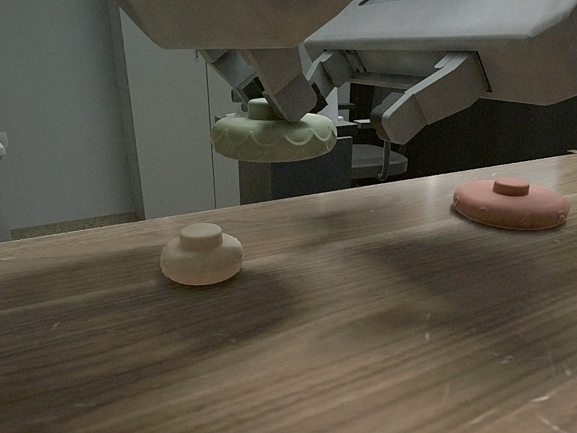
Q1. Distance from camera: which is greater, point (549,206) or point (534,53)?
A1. point (549,206)

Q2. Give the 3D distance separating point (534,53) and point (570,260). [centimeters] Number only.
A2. 17.5

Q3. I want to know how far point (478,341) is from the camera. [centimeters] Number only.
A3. 21.8

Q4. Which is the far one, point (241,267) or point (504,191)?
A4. point (504,191)

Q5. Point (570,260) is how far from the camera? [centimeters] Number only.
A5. 30.0

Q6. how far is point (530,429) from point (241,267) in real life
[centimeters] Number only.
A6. 16.9

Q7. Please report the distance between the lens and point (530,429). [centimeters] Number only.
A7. 16.9

